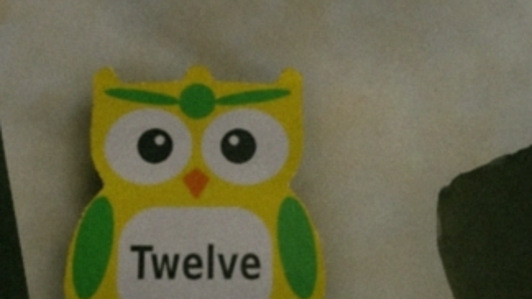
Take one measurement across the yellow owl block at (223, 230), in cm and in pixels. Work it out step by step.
Actual size ≈ 5.2 cm
Edge pixels: (75, 230), (316, 230)
Size in the image = 316 − 75 = 241 px
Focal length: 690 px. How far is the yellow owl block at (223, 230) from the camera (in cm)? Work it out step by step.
Depth = focal length × actual size / size in the image = 690 × 5.2 / 241 = 14.9 cm
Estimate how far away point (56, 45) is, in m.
0.180
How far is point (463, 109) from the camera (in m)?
0.176
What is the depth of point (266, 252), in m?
0.149
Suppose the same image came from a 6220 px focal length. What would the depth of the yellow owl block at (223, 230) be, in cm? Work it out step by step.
Depth = focal length × actual size / size in the image = 6220 × 5.2 / 241 = 134.2 cm
